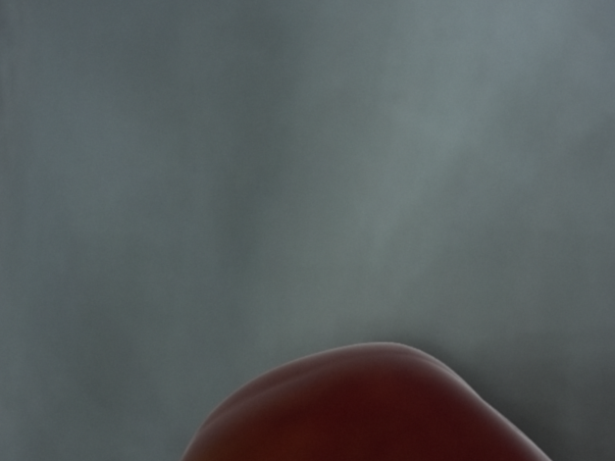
* **depth reading for the spot at pixel 331,394:** 7.8 cm
* **depth of the spot at pixel 371,383:** 7.8 cm
* **the spot at pixel 266,404 camera distance:** 8.1 cm
